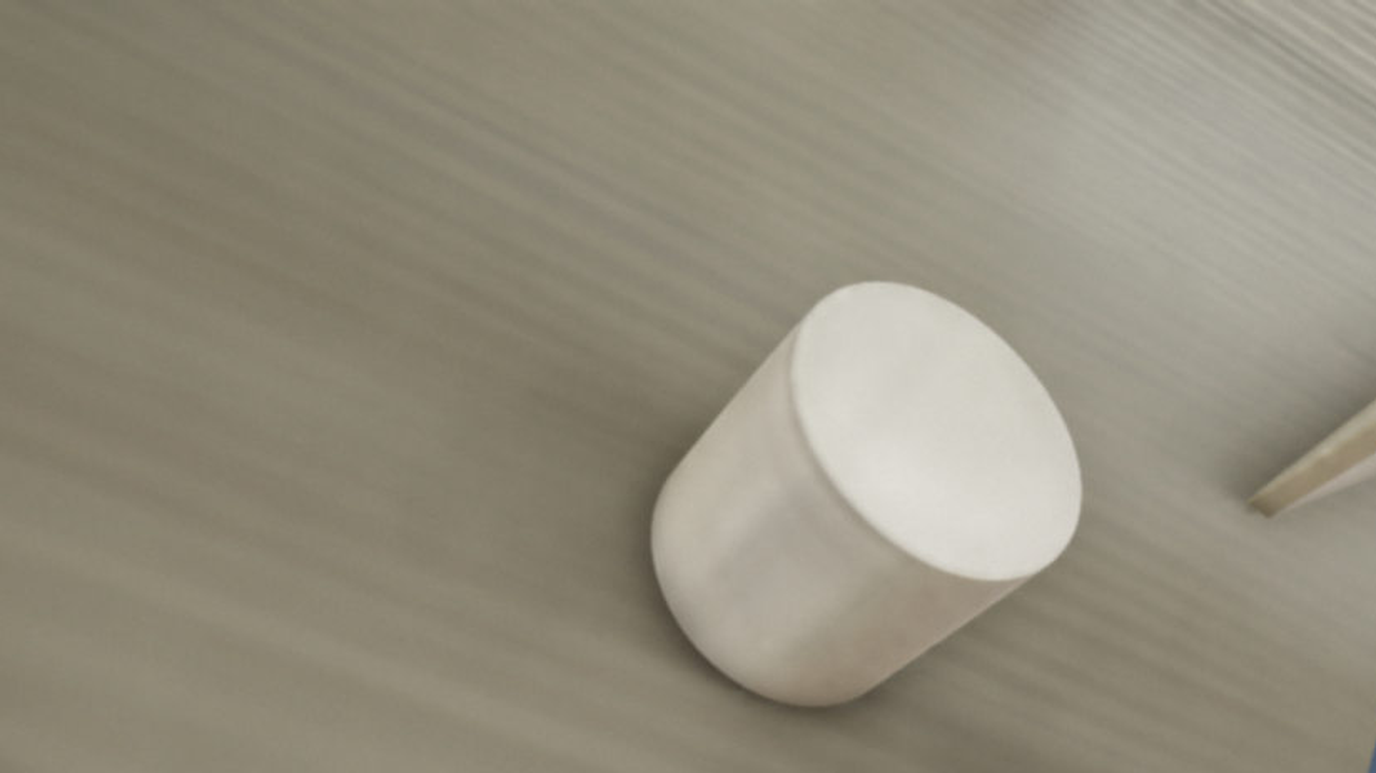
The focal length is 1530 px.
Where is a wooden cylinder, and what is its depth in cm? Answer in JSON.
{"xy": [834, 458], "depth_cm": 12.4}
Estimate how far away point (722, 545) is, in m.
0.136
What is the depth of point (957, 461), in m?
0.130
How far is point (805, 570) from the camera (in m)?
0.130
